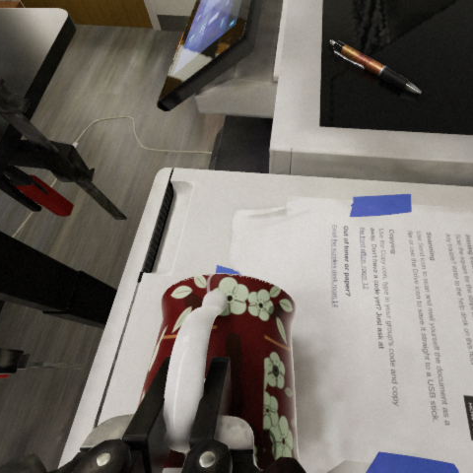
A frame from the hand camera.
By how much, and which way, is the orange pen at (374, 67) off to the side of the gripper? right 15.5 centimeters
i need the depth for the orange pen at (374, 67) 34.5 centimeters
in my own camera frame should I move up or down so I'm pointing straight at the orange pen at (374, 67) up
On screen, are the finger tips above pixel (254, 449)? yes
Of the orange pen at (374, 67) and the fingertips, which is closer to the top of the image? the orange pen at (374, 67)
